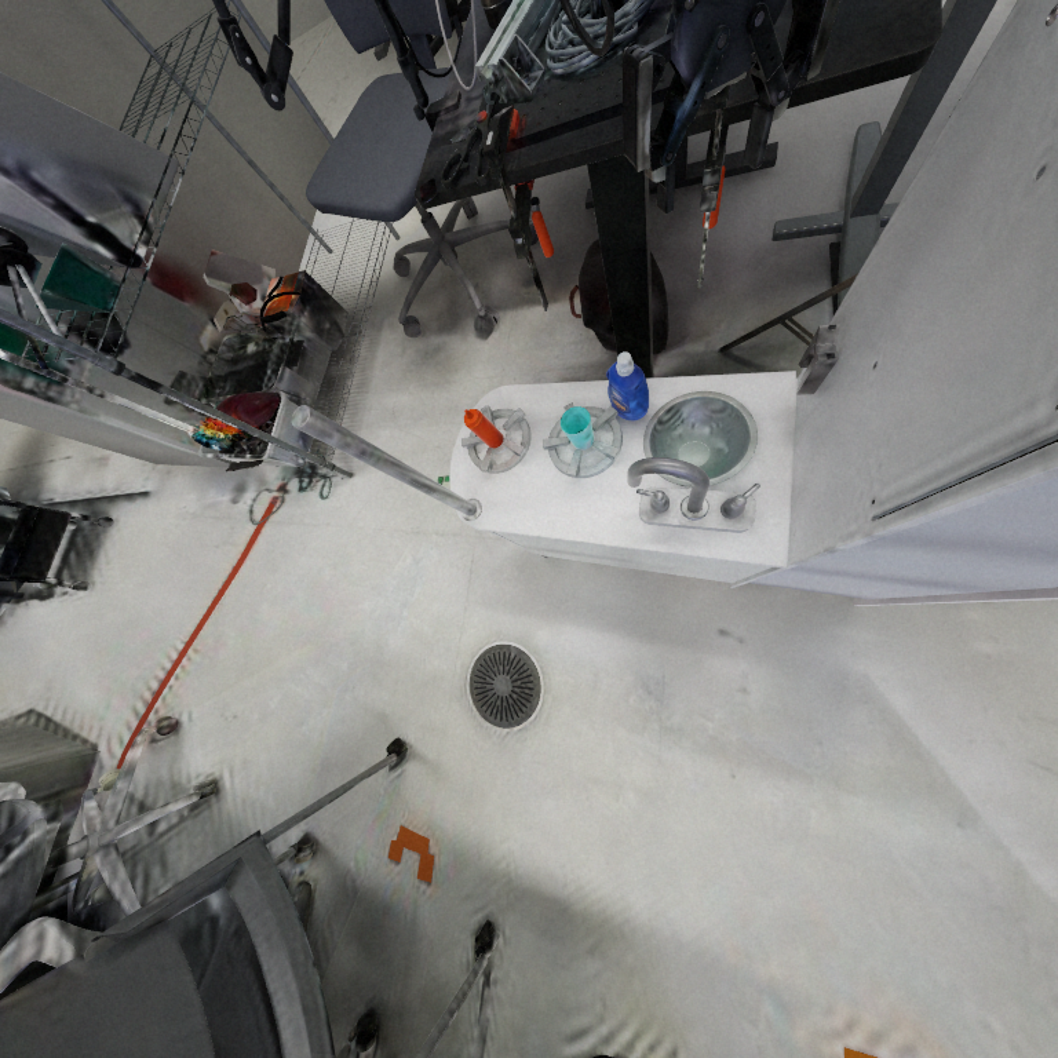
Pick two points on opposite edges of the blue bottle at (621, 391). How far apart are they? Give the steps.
Real size ≈ 6.3 cm
Edge pixels: (607, 391), (648, 391)
Apparent size = 648 − 607 = 41 px
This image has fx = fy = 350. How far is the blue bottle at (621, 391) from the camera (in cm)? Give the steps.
Depth = focal length × real size / apparent size = 350 × 6.3 / 41 = 53.8 cm
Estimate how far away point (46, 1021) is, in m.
0.444
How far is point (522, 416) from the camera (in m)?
0.655
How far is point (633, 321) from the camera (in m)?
0.773
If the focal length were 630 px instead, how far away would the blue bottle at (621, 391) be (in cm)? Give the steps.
Depth = focal length × real size / apparent size = 630 × 6.3 / 41 = 96.8 cm
